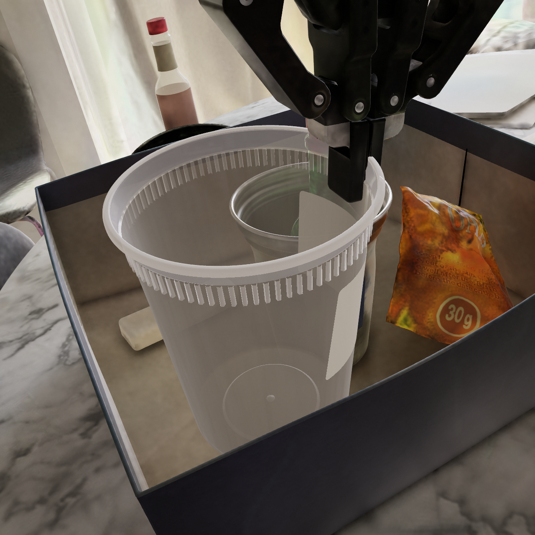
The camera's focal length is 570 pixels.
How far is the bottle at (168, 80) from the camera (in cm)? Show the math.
Physical size ~ 3.7 cm
Endpoints: (155, 84), (185, 76)
Size in pixels = sqrt((185 - 155)**2 + (84 - 76)**2) = 31 px
Distance from the camera = focal length * physical size / size in pixels = 570 * 3.7 / 31 = 68.0 cm
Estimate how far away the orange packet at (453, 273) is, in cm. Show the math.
Physical size ~ 8.9 cm
Endpoints: (446, 343), (460, 207)
Size in pixels = sqrt((460 - 446)**2 + (343 - 207)**2) = 137 px
Distance from the camera = focal length * physical size / size in pixels = 570 * 8.9 / 137 = 37.0 cm
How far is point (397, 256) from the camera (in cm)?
49.8
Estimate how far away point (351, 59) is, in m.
0.210
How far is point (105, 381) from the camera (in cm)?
40.5
